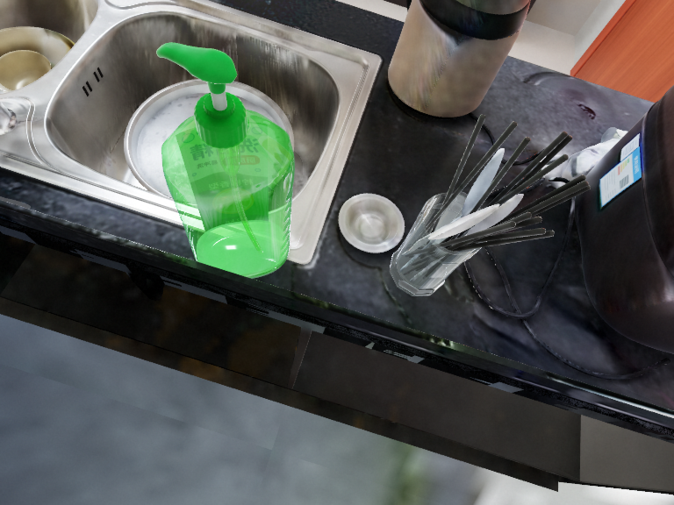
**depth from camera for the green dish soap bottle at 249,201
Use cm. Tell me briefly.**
Roughly 34.7 cm.

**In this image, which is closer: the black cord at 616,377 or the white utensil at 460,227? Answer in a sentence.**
The white utensil is closer.

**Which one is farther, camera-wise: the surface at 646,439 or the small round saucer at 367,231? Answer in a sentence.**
The surface at 646,439 is further away.

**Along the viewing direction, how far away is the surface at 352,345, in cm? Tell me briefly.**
Close to 117.4 cm.

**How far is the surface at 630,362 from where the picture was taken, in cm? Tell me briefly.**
53.2 cm, roughly.

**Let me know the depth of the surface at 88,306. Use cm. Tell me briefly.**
Roughly 112.0 cm.

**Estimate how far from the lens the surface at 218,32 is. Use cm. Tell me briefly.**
70.7 cm, roughly.

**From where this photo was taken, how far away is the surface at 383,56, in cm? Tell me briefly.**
Close to 70.5 cm.

